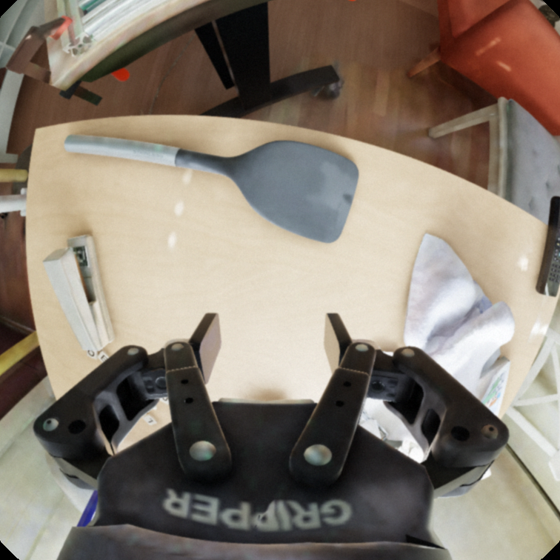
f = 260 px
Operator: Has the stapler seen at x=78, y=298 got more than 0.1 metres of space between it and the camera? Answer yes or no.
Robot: yes
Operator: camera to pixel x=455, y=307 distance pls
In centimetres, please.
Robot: Estimated at 24.8 centimetres.
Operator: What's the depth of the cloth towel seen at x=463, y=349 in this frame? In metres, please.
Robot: Approximately 0.257 metres.
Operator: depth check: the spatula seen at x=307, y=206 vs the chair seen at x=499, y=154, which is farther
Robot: That's the chair.
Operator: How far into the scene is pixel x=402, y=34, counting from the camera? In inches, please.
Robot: Maybe 29.2 inches.
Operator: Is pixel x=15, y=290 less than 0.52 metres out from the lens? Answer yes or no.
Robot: no
